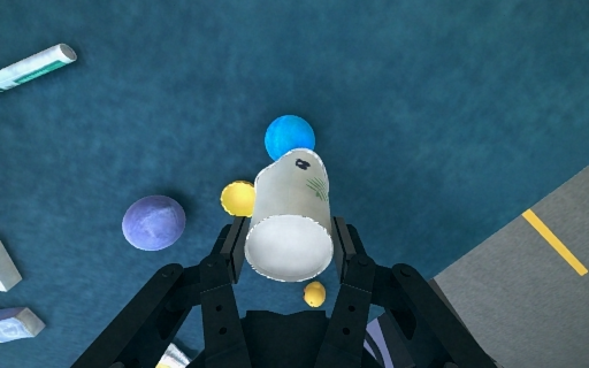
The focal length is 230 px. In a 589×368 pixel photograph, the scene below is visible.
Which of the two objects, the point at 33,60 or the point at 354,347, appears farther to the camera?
the point at 33,60

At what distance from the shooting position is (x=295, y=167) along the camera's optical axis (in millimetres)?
170

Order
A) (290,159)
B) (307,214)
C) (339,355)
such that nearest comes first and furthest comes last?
1. (339,355)
2. (307,214)
3. (290,159)

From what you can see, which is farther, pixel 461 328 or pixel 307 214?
pixel 307 214

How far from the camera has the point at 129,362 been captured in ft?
0.26

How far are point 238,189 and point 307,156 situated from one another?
4.96 inches

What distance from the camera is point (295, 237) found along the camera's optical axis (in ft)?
0.45

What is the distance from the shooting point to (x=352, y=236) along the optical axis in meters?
0.14

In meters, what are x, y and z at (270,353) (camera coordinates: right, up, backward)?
(-0.008, -0.056, -0.076)

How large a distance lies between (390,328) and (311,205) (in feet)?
1.78

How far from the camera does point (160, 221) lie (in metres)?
0.24

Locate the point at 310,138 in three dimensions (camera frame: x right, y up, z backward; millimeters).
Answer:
(15, 43, -217)

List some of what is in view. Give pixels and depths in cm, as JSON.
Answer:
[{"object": "small yellow duck", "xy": [314, 296], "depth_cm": 33.0}, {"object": "white paper cup", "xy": [274, 245], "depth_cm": 14.0}, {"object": "purple ball", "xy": [166, 215], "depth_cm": 24.9}, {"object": "white marker", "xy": [27, 74], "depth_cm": 21.7}]

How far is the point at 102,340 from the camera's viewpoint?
79 millimetres

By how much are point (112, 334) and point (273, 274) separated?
8.5 cm

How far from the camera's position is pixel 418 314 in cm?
9.0

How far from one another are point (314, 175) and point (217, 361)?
0.13 metres

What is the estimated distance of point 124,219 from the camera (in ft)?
0.80
